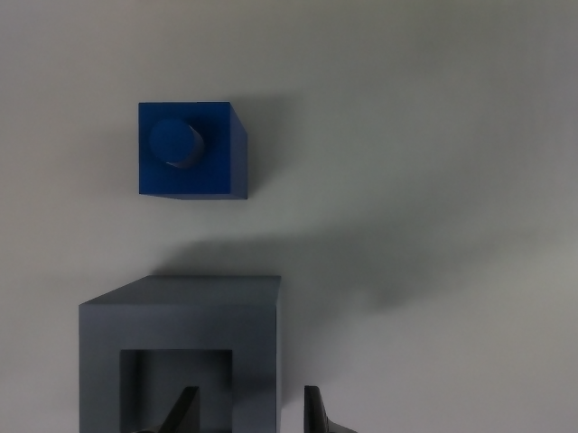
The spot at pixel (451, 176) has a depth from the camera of 25 centimeters.
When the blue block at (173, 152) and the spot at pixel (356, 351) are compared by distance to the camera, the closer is the blue block at (173, 152).
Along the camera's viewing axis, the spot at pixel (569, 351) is 25 centimeters out.
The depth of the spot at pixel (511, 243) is 25 centimeters.
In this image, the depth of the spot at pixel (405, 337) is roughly 25 centimeters.
